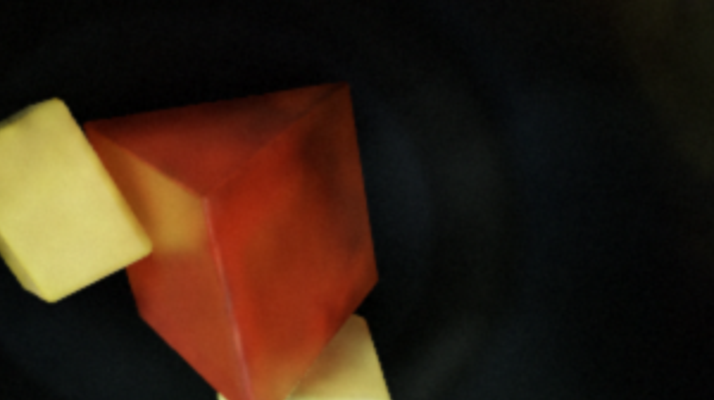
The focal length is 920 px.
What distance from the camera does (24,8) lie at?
5.71 inches

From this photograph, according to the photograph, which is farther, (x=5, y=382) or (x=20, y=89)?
(x=5, y=382)

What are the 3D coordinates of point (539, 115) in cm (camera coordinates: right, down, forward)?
(2.9, -1.4, 15.1)

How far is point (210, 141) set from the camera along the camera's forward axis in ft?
0.451

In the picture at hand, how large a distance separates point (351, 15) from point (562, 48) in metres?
0.035

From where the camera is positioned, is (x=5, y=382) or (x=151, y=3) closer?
(x=151, y=3)

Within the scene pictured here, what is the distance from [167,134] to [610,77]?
66 mm

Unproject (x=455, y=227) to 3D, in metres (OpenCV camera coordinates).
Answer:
(0.018, 0.005, 0.169)

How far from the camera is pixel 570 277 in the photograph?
16.2cm

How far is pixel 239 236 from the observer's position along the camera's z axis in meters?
0.127

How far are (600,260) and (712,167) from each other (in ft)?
0.119

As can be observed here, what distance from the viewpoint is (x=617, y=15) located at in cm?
11.9

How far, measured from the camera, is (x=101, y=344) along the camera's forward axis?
0.175 metres

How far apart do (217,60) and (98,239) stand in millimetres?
35

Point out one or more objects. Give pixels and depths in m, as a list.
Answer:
- red block [243, 182]: 0.127 m
- yellow block [84, 229]: 0.142 m

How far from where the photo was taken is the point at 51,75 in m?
0.151

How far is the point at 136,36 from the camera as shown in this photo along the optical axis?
0.490 feet
